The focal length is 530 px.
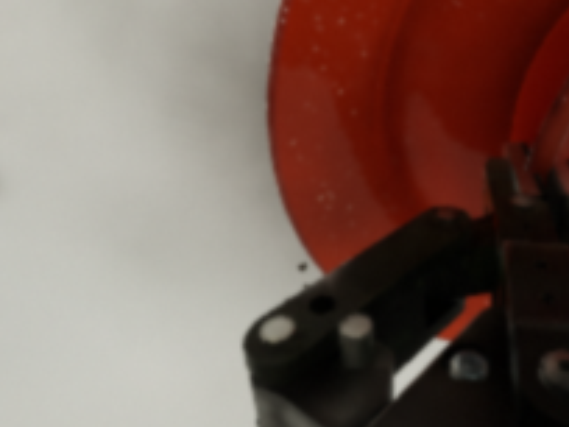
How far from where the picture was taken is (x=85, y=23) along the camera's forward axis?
0.578 feet

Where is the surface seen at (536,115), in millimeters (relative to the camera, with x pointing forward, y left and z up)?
(141, -74, 29)

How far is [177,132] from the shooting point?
20.2cm

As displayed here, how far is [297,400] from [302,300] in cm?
1.7

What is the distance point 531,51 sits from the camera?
0.177 metres

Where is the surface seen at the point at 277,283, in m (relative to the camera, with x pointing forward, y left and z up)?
(0.253, 0.000, -0.031)

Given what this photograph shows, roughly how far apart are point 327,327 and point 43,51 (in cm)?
14.0

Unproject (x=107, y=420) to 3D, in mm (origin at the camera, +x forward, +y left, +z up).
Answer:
(293, 81, -100)

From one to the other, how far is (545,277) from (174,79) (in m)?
0.144

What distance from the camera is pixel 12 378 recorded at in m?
0.266

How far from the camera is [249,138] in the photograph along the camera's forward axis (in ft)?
0.675

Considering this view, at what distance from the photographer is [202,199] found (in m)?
0.220

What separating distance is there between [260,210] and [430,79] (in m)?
0.089

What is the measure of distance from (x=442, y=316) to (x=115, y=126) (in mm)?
134

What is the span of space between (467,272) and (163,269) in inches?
6.06

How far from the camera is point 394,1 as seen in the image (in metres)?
0.153

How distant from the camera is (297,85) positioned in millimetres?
158

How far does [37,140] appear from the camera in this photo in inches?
7.83
